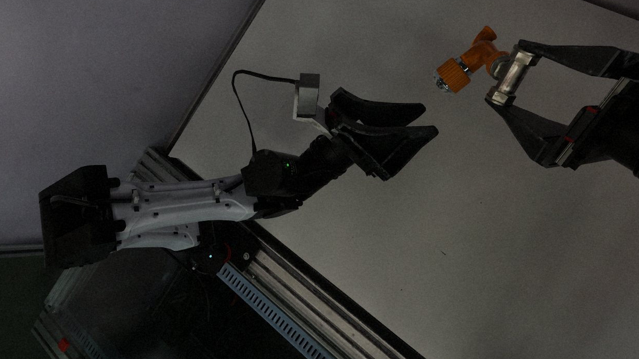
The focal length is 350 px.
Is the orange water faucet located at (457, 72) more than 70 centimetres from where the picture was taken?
nope
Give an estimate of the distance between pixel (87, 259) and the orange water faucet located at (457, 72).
49.1 centimetres
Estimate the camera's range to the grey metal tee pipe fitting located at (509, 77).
33.2 centimetres
